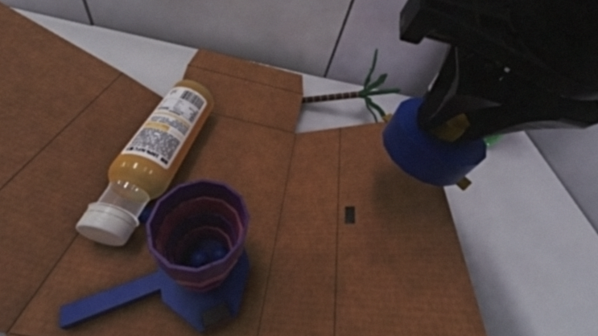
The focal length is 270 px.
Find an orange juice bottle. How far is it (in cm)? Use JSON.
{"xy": [137, 161], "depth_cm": 24.3}
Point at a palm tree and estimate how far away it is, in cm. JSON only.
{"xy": [344, 96], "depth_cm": 40.9}
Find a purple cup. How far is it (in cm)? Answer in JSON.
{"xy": [195, 207], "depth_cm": 21.3}
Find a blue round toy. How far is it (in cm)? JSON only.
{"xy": [403, 139], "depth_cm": 19.6}
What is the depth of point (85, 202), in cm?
25.5
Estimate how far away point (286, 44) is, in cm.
45.4
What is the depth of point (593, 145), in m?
0.413
